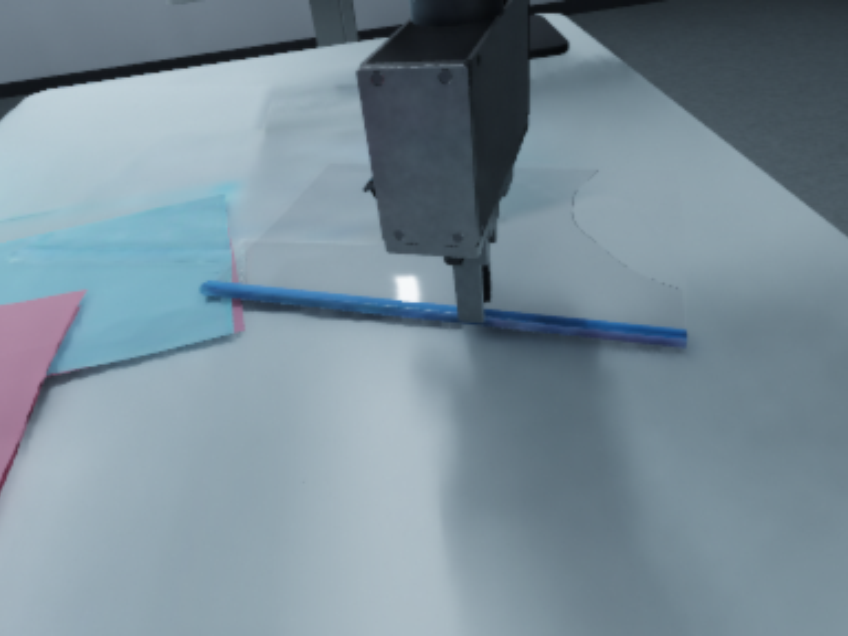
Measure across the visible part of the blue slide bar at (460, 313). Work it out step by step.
True size ≈ 31.4 cm
Endpoints: (201, 285), (686, 339)
Size in pixels = √((686 − 201)² + (339 − 285)²) = 488 px
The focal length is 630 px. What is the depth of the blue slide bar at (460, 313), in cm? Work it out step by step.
Distance = focal length × true size ÷ size in pixels = 630 × 31.4 ÷ 488 = 40.5 cm
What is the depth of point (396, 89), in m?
0.241
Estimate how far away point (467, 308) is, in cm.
37.5
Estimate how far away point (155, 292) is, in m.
0.465
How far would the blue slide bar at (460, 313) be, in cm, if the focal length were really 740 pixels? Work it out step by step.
Distance = focal length × true size ÷ size in pixels = 740 × 31.4 ÷ 488 = 47.6 cm
